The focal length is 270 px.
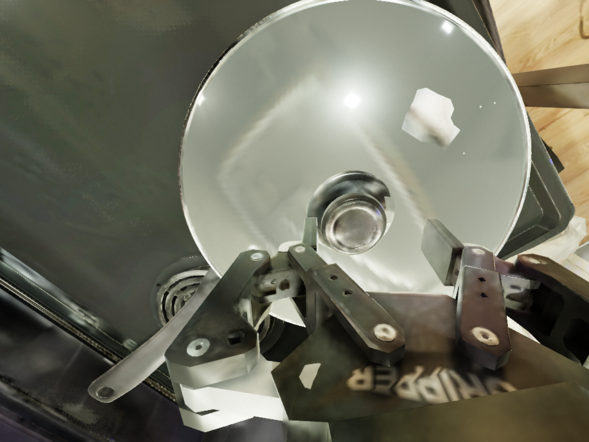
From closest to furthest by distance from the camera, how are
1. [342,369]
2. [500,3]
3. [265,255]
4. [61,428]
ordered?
[342,369] → [265,255] → [61,428] → [500,3]

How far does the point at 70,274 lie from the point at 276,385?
41.4cm

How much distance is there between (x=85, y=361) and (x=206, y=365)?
428 millimetres

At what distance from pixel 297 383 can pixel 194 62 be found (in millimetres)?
279

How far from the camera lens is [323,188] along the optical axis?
0.599 ft

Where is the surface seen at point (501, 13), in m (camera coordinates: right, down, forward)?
(0.727, -0.720, 0.915)

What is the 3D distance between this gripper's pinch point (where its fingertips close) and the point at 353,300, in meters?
0.092

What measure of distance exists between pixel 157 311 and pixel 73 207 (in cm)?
15.7

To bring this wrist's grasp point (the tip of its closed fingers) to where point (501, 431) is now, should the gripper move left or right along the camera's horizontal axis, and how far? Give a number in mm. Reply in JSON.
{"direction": "left", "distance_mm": 19}

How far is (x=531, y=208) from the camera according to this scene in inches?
11.05

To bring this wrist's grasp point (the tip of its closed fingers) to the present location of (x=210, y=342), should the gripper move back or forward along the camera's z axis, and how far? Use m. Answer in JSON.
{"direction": "back", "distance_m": 0.093}

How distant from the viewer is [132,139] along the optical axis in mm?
290

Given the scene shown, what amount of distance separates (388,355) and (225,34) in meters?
0.278

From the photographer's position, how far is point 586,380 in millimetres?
63

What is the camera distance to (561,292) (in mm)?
91

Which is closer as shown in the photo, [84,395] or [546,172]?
[546,172]

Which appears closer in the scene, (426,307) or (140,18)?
(426,307)

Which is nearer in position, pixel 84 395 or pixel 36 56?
pixel 36 56

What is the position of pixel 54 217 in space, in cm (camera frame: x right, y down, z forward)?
(-27.9, -0.3, 33.6)

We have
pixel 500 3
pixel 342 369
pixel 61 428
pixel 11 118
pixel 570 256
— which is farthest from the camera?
pixel 570 256

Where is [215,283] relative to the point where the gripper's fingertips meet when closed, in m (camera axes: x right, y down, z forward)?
(-0.118, 0.053, 0.091)

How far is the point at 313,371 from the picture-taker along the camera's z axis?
0.071 metres

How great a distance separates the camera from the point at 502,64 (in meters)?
0.166

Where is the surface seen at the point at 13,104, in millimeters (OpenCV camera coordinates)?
(-276, -115, 287)

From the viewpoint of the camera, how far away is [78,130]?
0.956ft

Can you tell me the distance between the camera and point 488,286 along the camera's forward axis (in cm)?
8.6

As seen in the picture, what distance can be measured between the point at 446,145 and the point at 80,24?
32.3 cm
